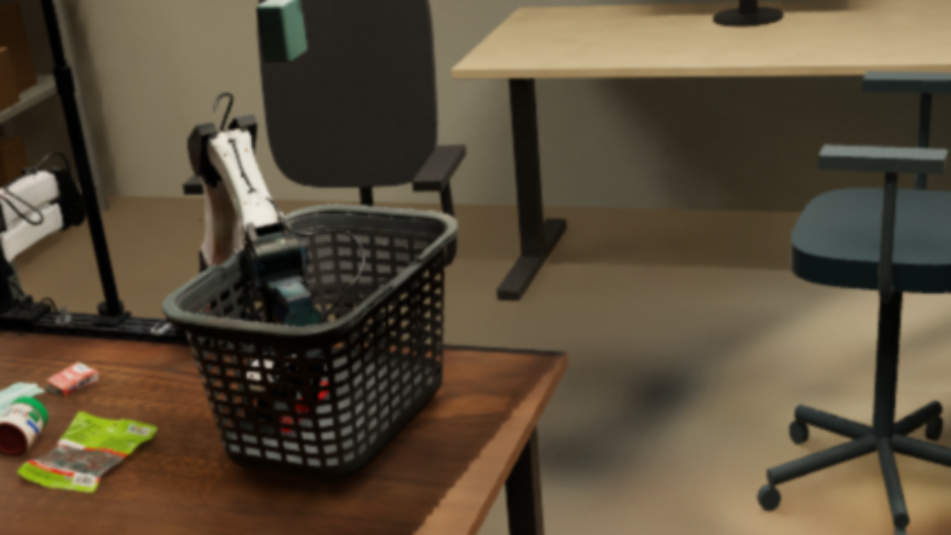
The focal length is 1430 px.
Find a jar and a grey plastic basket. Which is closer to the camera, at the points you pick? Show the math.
Jar: at (30, 424), depth ≈ 223.0 cm
Grey plastic basket: at (306, 452), depth ≈ 200.8 cm
Depths: 200.8 < 223.0
Closer to the camera: grey plastic basket
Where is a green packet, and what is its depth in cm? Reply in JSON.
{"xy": [89, 462], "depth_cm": 216.5}
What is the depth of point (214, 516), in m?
2.02
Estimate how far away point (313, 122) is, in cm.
369.7
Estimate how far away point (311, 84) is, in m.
3.66
